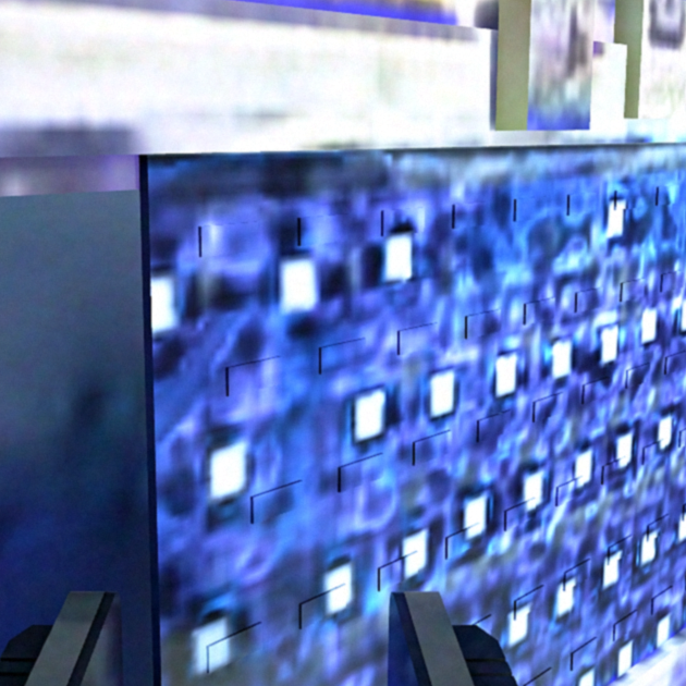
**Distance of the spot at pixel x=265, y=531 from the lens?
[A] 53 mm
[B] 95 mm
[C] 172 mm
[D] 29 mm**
[C] 172 mm

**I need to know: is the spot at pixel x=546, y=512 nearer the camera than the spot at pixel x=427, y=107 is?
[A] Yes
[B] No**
[B] No

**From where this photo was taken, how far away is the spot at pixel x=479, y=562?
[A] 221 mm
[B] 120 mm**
[A] 221 mm

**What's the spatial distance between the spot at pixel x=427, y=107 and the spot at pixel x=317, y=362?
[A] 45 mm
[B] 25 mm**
[A] 45 mm

